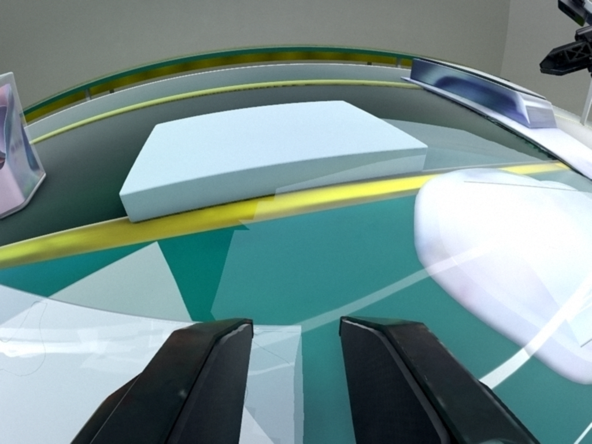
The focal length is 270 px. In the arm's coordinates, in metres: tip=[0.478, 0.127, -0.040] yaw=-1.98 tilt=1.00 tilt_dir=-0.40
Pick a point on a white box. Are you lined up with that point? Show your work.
White box: at (230, 162)
Where the gripper would land, going straight down: (300, 348)
Error right in the image ≈ -0.039 m
Error up in the image ≈ 0.099 m
Image right, in the arm's axes = (cos(yaw), sin(yaw)) = (cos(-1.98), sin(-1.98)) = (-0.398, -0.917)
Image up, in the arm's axes = (-sin(yaw), cos(yaw)) = (0.917, -0.398)
Move = error right · image right + error up · image up = -0.039 · (-0.398, -0.917) + 0.099 · (0.917, -0.398) = (0.106, -0.004) m
Target = tip + move = (0.478, 0.127) + (0.106, -0.004) = (0.584, 0.123) m
Distance to move = √(0.106² + (-0.004)²) = 0.106 m
Lined up (within 0.02 m)? 0.106 ≥ 0.02, so no
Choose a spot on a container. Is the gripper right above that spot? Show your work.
Container: at (1, 216)
Where the gripper would land, going straight down: (300, 348)
Error right in the image ≈ -0.286 m
Error up in the image ≈ 0.079 m
Image right, in the arm's axes = (cos(yaw), sin(yaw)) = (cos(-1.98), sin(-1.98)) = (-0.398, -0.917)
Image up, in the arm's axes = (-sin(yaw), cos(yaw)) = (0.917, -0.398)
Move = error right · image right + error up · image up = -0.286 · (-0.398, -0.917) + 0.079 · (0.917, -0.398) = (0.186, 0.231) m
Target = tip + move = (0.478, 0.127) + (0.186, 0.231) = (0.664, 0.358) m
Distance to move = √(0.186² + 0.231²) = 0.297 m
Lined up (within 0.02 m)? 0.297 ≥ 0.02, so no
